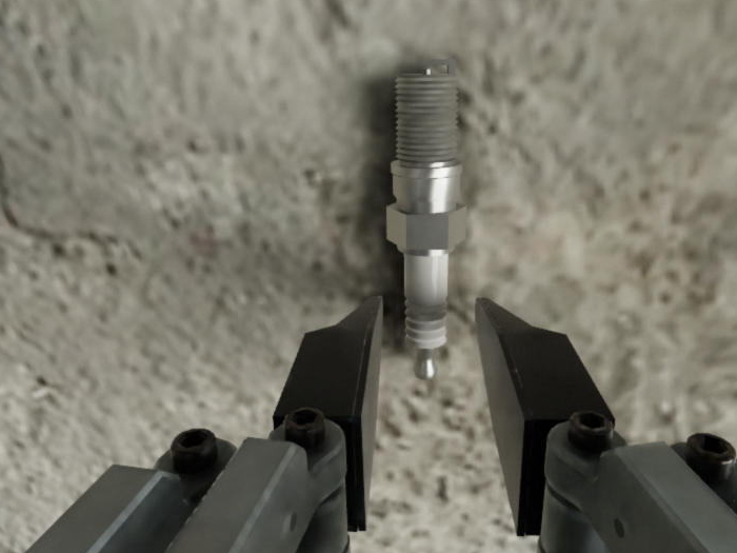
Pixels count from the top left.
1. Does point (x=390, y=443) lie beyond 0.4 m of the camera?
No.
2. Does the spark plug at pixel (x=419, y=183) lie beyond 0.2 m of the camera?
No.
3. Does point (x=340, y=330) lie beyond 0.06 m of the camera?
Yes.
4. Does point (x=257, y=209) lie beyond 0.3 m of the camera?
No.
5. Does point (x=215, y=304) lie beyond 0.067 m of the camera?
Yes.
